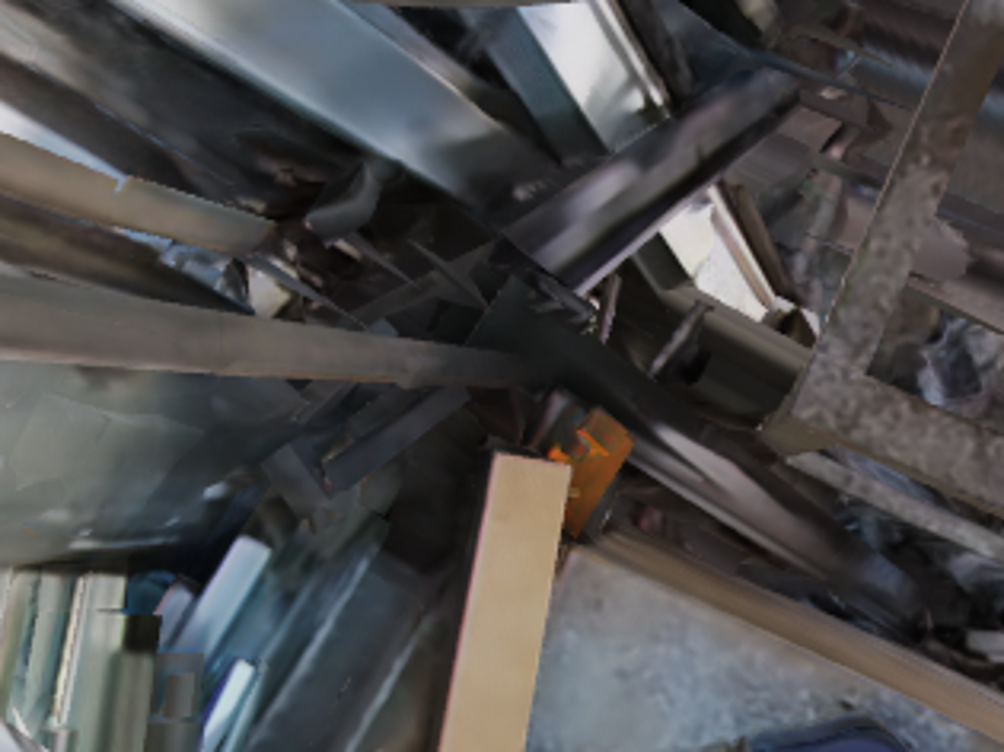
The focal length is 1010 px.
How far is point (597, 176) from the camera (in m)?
0.718
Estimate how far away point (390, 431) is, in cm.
52.9
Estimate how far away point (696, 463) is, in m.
0.724
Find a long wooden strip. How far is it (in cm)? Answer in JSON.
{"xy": [489, 673], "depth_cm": 50.9}
